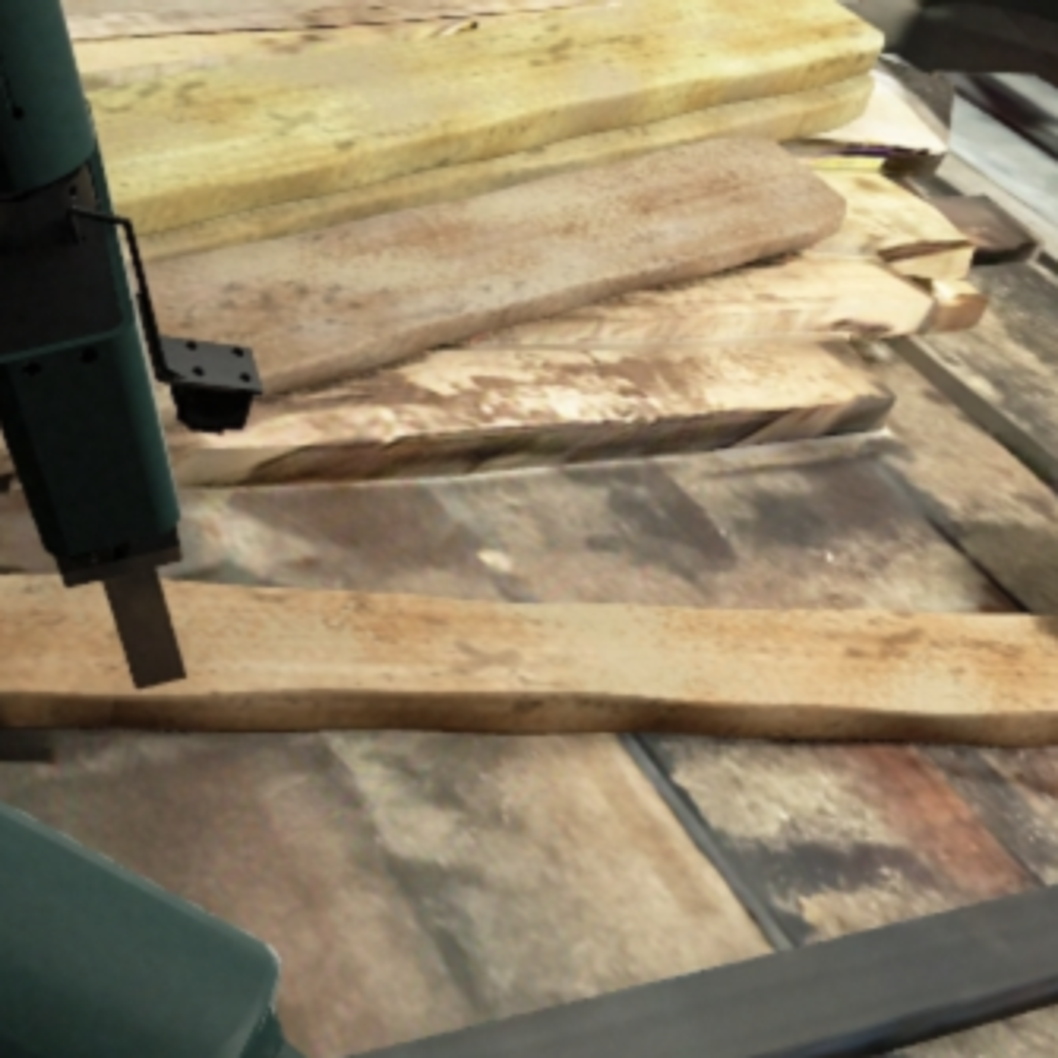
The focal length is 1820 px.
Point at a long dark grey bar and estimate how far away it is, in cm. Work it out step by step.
Position in the image: (990, 961)
Edge pixels: (841, 935), (870, 1057)
Size in pixels = √((870 - 841)² + (1057 - 935)²) = 125 px
Physical size ≈ 4.1 cm
Depth = focal length · physical size / size in pixels = 1820 · 4.1 / 125 = 59.7 cm
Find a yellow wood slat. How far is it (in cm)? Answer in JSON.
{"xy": [244, 143], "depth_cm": 85.5}
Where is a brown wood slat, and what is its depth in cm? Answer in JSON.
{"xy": [570, 247], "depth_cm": 91.0}
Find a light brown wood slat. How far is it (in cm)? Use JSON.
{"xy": [405, 680], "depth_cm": 67.6}
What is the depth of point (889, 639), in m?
0.766
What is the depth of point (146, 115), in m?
0.852
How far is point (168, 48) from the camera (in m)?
0.932
